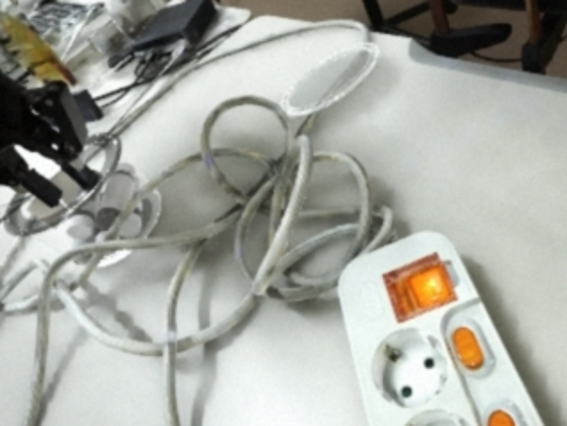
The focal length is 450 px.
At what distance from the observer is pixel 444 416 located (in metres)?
0.22

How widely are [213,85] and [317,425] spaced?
46.7cm

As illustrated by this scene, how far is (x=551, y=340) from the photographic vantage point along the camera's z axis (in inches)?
9.25

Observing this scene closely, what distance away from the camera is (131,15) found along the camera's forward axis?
33.63 inches

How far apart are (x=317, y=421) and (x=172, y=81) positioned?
1.730ft

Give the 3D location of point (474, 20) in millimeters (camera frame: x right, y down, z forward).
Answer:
(751, -755, 1635)

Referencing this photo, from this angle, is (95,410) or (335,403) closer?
(335,403)

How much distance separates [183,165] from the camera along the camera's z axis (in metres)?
0.45

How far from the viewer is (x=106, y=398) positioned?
367mm

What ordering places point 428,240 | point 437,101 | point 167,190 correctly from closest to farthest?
point 428,240
point 437,101
point 167,190

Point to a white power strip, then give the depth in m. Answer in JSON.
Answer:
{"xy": [414, 298], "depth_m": 0.248}

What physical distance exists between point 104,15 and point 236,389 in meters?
1.06

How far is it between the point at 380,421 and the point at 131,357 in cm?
22.8

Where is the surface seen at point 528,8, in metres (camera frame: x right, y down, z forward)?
(0.224, -0.188, 0.374)

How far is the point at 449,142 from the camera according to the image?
355mm

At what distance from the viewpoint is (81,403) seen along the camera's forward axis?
37.6 centimetres

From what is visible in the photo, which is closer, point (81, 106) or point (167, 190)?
point (167, 190)

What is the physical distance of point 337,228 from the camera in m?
0.35

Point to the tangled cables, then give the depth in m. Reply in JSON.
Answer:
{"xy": [274, 181], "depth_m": 0.374}
